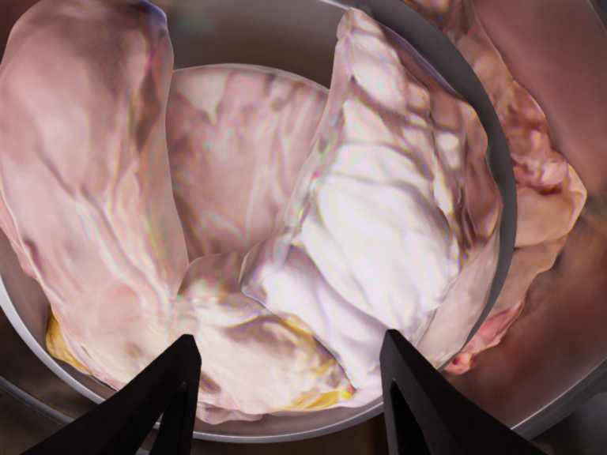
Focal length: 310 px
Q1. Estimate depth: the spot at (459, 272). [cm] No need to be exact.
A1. 13 centimetres.

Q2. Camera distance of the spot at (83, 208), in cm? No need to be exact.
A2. 10 centimetres.

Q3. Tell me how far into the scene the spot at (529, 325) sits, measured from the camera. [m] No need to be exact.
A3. 0.26 metres.

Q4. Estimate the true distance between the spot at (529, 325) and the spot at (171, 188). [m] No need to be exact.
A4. 0.34 metres.

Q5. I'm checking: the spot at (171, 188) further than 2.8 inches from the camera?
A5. Yes.

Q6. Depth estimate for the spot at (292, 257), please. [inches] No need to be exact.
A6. 5 inches.

